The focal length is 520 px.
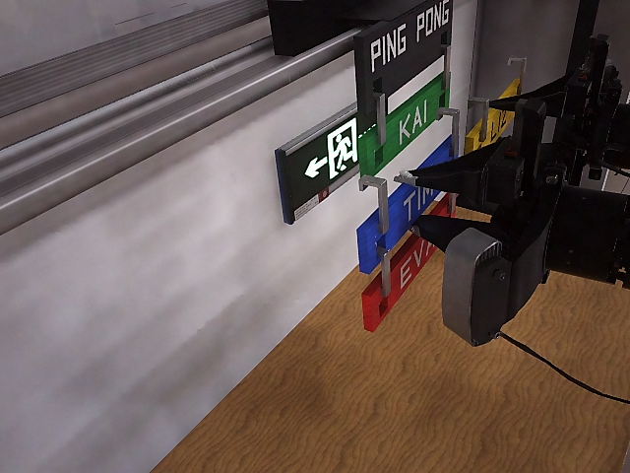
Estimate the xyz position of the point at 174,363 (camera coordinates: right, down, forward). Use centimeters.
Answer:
(-25.2, 22.7, 92.7)

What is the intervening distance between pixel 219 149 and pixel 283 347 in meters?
0.385

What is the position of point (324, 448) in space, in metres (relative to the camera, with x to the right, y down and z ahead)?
(0.009, 0.206, 0.501)

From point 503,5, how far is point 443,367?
1300mm

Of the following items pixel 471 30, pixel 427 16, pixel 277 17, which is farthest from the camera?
pixel 471 30

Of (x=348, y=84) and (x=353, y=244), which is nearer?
(x=348, y=84)

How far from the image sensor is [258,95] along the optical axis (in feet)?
1.060

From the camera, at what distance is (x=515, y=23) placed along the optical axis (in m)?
1.502

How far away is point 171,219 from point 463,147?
3.957ft

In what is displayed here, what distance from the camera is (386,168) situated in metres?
1.345

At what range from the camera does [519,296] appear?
310 mm

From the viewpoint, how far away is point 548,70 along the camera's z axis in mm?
1513

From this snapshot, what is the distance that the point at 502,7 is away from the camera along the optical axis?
150.1cm

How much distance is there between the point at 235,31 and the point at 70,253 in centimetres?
41.4

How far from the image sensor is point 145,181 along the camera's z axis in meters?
0.756

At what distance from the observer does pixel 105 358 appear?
79.8 centimetres

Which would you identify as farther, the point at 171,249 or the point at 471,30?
the point at 471,30

